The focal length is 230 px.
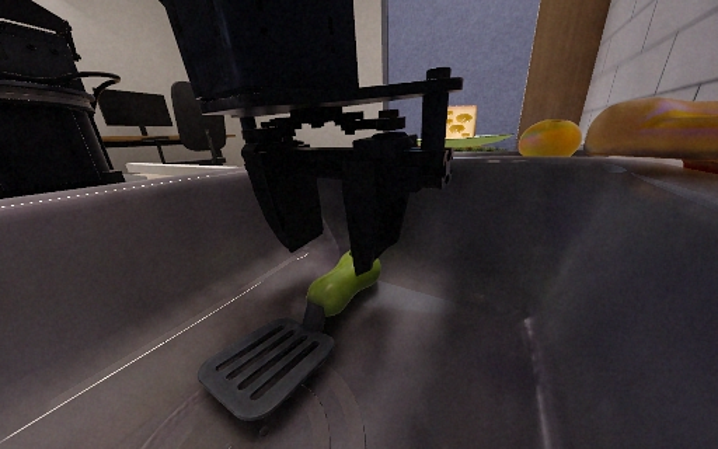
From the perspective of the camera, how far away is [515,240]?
10.3cm

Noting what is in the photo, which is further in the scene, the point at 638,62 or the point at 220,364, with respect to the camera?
the point at 638,62

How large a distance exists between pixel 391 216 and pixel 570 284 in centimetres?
6.3

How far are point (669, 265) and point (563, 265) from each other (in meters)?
0.046

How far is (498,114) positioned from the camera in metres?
0.823

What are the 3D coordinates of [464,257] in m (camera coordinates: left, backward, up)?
(-0.054, -0.116, -0.017)

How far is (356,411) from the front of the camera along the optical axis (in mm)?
68

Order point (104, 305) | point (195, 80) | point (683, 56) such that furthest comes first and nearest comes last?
point (683, 56), point (104, 305), point (195, 80)

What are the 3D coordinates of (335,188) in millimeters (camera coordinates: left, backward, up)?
(15, -148, 23)

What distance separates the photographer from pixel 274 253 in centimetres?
14.8

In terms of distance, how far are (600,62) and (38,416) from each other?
51.6 centimetres

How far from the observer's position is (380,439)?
62mm

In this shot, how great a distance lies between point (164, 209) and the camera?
9.9 centimetres

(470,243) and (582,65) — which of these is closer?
(470,243)

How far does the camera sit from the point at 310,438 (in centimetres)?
6.3

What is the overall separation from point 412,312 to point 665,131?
9.3cm

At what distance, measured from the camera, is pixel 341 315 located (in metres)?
0.107
